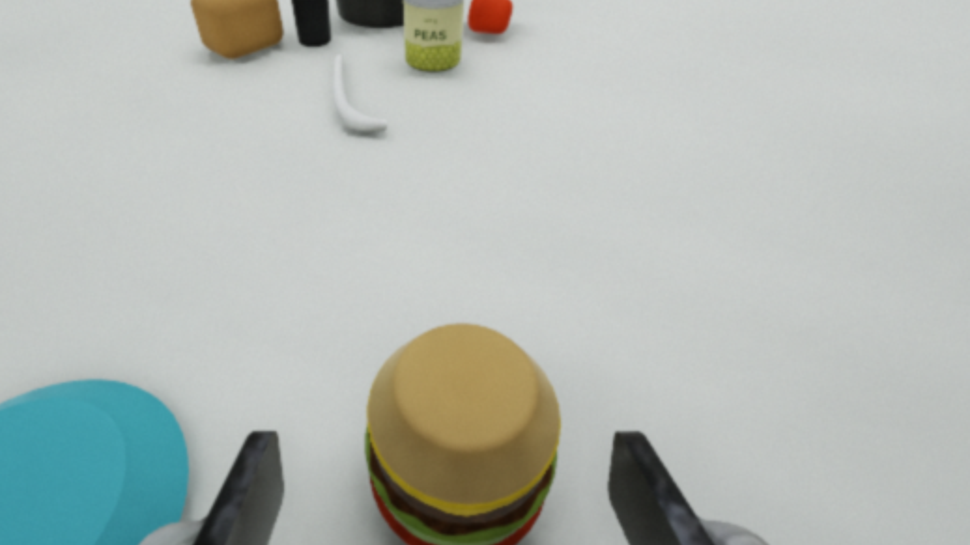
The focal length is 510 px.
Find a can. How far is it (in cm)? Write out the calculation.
Pixel: (436, 21)
Endpoints: (403, 28), (463, 28)
Apparent size = 463 - 403 = 60 px
Physical size ≈ 4.4 cm
Depth = focal length * physical size / apparent size = 510 * 4.4 / 60 = 37.4 cm
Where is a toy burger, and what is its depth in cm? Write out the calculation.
Pixel: (486, 409)
Endpoints: (364, 438), (556, 451)
Apparent size = sqrt((556 - 364)^2 + (451 - 438)^2) = 192 px
Physical size ≈ 4.6 cm
Depth = focal length * physical size / apparent size = 510 * 4.6 / 192 = 12.2 cm
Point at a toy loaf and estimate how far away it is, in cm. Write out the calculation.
Pixel: (240, 2)
Endpoints: (198, 28), (280, 8)
Apparent size = sqrt((280 - 198)^2 + (28 - 8)^2) = 84 px
Physical size ≈ 6.4 cm
Depth = focal length * physical size / apparent size = 510 * 6.4 / 84 = 38.9 cm
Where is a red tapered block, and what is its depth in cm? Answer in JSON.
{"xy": [496, 19], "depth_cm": 42.2}
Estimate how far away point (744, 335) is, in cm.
20.6
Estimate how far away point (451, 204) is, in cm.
26.8
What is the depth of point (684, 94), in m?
0.361
